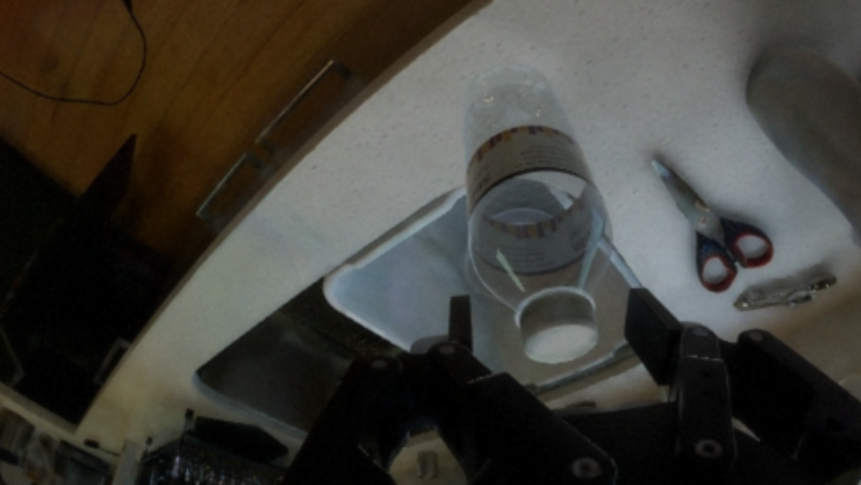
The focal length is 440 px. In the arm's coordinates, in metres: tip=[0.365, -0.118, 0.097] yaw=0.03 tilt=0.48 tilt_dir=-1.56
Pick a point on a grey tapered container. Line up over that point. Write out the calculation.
Grey tapered container: pixel (840, 135)
Where the gripper would land: (510, 126)
Error right in the image ~ 0.196 m
Error up in the image ~ 0.046 m (measured parallel to the ground, though from here the point appears below the landing spot)
Image right, in the arm's axes = (cos(yaw), sin(yaw)) = (cos(0.03), sin(0.03)) = (1.000, 0.030)
Image up, in the arm's axes = (-sin(yaw), cos(yaw)) = (-0.030, 1.000)
Move = error right * image right + error up * image up = 0.196 * (1.000, 0.030) + 0.046 * (-0.030, 1.000) = (0.195, 0.052) m
Goal = tip + move = (0.365, -0.118) + (0.195, 0.052) = (0.560, -0.066) m
Length of the move = sqrt(0.195**2 + 0.052**2) = 0.202 m
Already lined up (within 0.02 m)? 0.202 >= 0.02, so no
